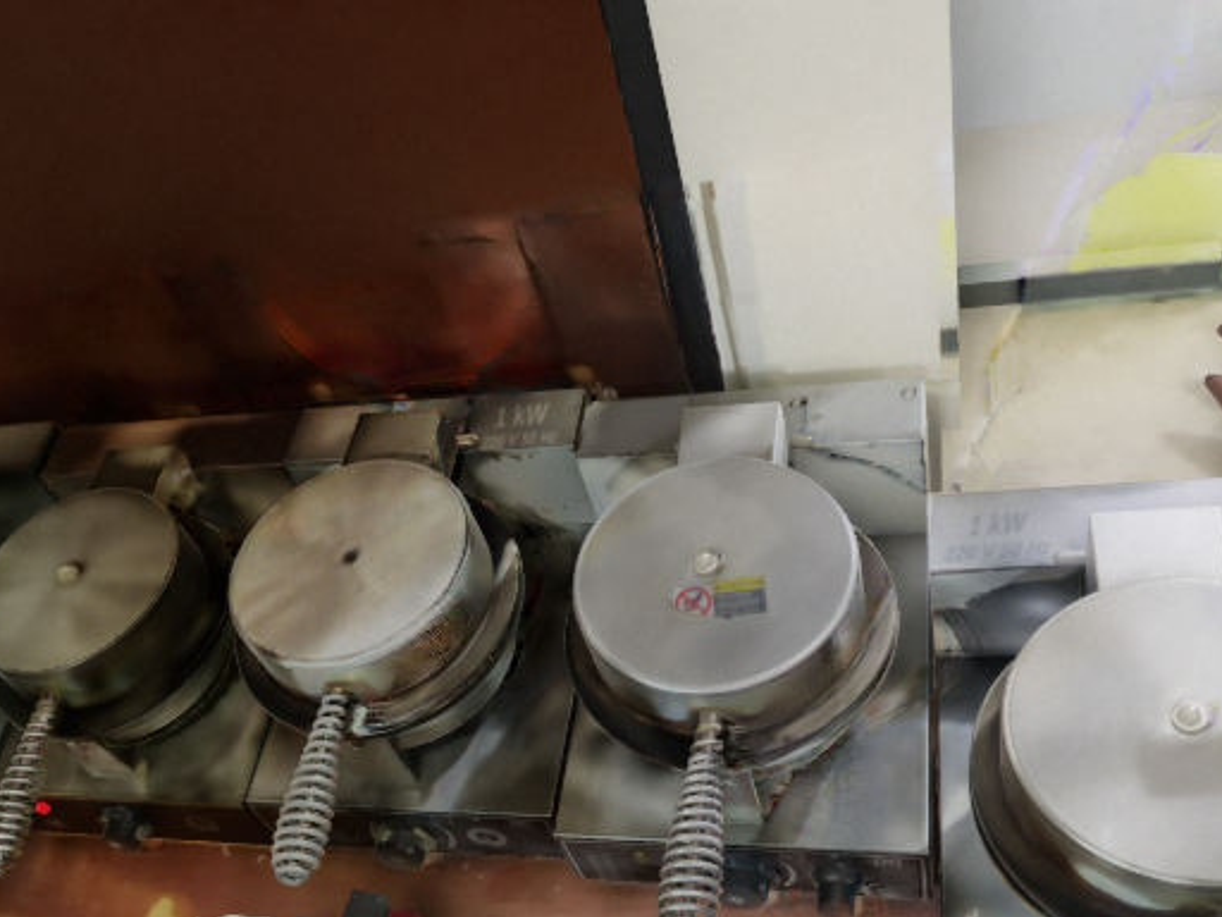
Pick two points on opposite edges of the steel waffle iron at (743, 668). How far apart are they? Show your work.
Real size ≈ 35.1 cm
Edge pixels: (743, 389), (743, 909)
Size in pixels = 909 - 389 = 520 px
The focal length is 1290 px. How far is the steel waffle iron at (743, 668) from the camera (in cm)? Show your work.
Distance = focal length × real size / size in pixels = 1290 × 35.1 / 520 = 87.1 cm
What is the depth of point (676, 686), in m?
0.751
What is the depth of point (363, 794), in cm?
96.6
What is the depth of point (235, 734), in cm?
103.9
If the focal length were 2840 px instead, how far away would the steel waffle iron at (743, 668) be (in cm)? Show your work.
Distance = focal length × real size / size in pixels = 2840 × 35.1 / 520 = 191.7 cm
